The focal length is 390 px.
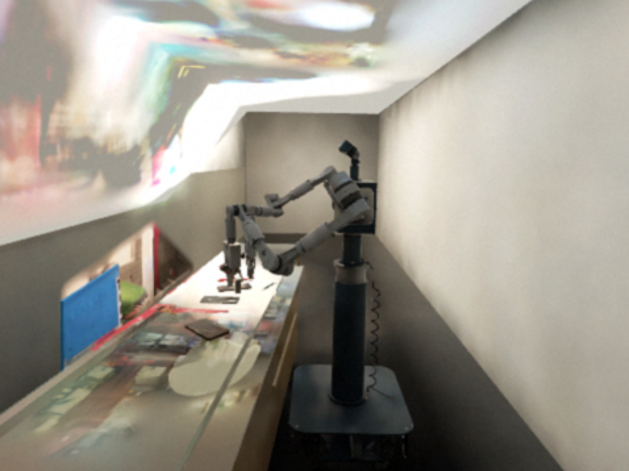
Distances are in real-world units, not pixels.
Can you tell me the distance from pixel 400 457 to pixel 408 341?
3.969ft

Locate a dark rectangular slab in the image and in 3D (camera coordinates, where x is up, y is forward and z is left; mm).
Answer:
[213, 329], at (-322, 1384, 351)

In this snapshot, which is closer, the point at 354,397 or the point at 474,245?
the point at 354,397

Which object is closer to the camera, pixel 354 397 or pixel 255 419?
pixel 255 419

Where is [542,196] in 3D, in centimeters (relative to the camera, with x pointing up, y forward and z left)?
(20.1, 192.5, -114.5)

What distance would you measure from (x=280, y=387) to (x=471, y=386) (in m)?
1.200

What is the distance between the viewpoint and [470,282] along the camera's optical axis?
2.849 meters

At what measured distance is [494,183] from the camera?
2447mm

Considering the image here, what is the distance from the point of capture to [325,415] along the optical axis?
5.781 ft

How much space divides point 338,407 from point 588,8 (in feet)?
6.684

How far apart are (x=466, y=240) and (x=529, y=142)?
3.370 ft

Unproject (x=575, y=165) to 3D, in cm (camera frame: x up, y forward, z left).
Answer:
(31.4, 167.3, -114.7)

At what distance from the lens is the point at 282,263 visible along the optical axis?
4.596 ft

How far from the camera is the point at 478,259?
2.706m

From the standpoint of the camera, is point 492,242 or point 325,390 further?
point 492,242

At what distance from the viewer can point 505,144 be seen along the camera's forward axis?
228.3 centimetres

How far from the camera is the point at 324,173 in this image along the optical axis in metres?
2.053

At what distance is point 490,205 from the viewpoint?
250.9cm
